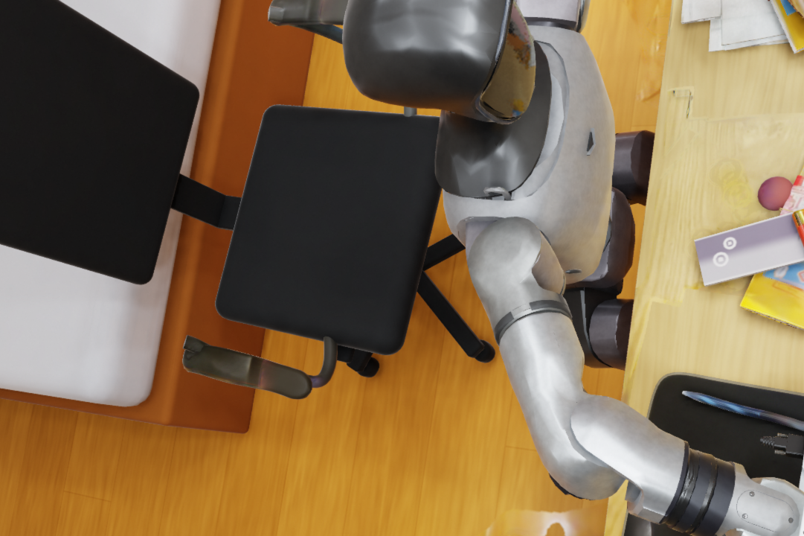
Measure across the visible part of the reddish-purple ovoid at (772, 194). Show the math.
Actual size ≈ 3.9 cm
Edges: (766, 208), (782, 176)
Size in pixels = √((782 - 766)² + (208 - 176)²) = 36 px
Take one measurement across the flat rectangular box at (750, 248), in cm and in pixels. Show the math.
Actual size ≈ 5.7 cm
Edges: (744, 225), (757, 273)
Size in pixels = √((757 - 744)² + (273 - 225)²) = 50 px
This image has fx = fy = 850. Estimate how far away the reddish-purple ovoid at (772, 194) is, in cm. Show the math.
Distance = focal length · actual size / size in pixels = 850 · 3.9 / 36 = 92.1 cm
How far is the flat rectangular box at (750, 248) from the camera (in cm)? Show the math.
Distance = focal length · actual size / size in pixels = 850 · 5.7 / 50 = 96.9 cm
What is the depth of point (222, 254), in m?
2.034
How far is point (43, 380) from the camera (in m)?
1.853
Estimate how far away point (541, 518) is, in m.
1.824
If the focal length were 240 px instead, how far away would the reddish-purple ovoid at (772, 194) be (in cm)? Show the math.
Distance = focal length · actual size / size in pixels = 240 · 3.9 / 36 = 26.0 cm
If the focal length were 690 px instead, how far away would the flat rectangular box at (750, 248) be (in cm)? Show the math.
Distance = focal length · actual size / size in pixels = 690 · 5.7 / 50 = 78.7 cm
